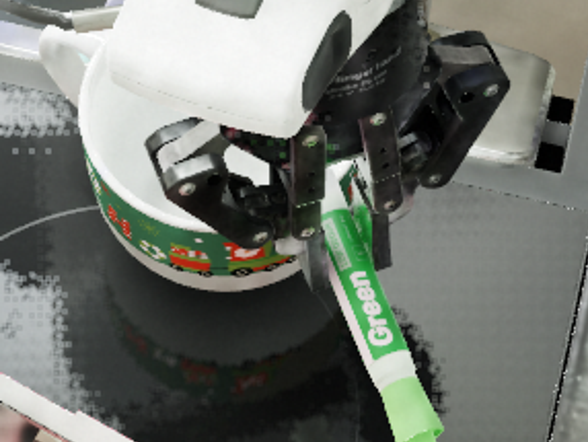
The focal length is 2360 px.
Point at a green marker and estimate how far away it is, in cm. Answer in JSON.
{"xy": [352, 266], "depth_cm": 91.4}
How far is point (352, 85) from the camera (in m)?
0.793
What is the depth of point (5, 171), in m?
1.071
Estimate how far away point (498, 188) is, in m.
1.089
